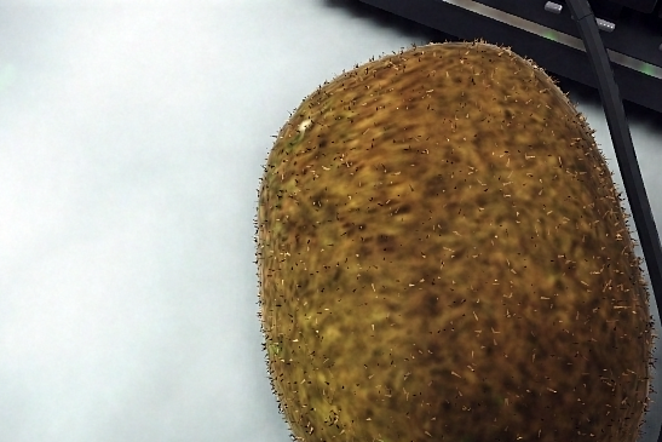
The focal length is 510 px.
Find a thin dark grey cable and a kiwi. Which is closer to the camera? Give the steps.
Thin dark grey cable: at (604, 85), depth ≈ 8.3 cm
Kiwi: at (513, 235), depth ≈ 5.7 cm
Comparison: 5.7 < 8.3
Closer to the camera: kiwi
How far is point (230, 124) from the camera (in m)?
0.122
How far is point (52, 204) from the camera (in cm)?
11.7
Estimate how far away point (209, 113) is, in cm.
12.3
